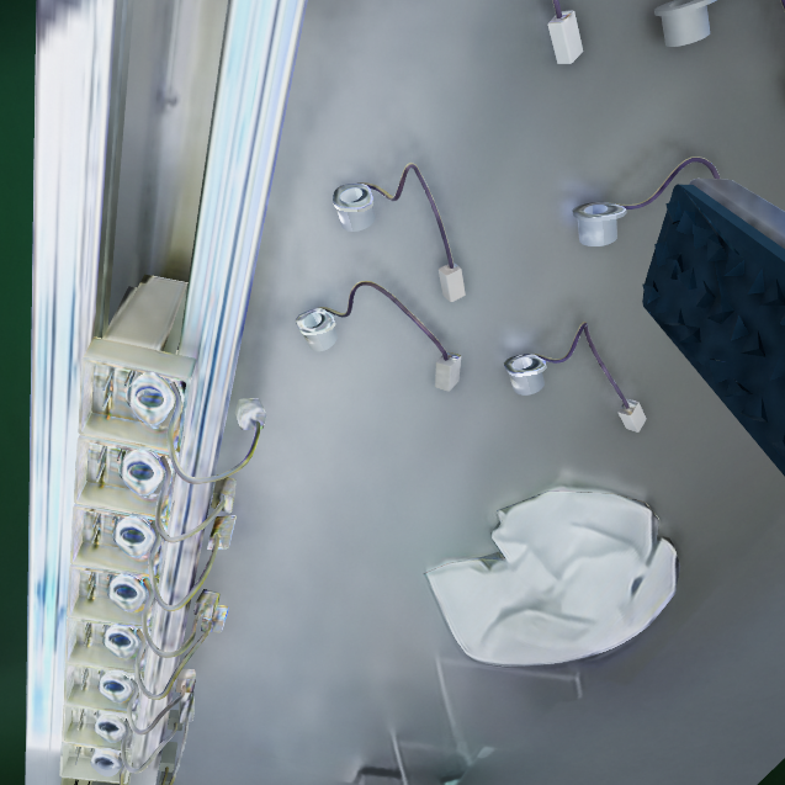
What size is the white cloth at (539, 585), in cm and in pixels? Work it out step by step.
True size ~ 21.1 cm
Edges: (451, 630), (657, 528)
Size in the image = sqrt((657 - 451)**2 + (630 - 528)**2) = 230 px
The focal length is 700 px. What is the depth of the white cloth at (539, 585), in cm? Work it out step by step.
Depth = focal length * true size / size in the image = 700 * 21.1 / 230 = 64.2 cm
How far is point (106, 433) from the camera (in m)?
0.368
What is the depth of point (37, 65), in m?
0.286
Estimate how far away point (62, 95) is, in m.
0.293
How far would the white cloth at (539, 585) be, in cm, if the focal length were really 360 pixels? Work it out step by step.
Depth = focal length * true size / size in the image = 360 * 21.1 / 230 = 33.0 cm
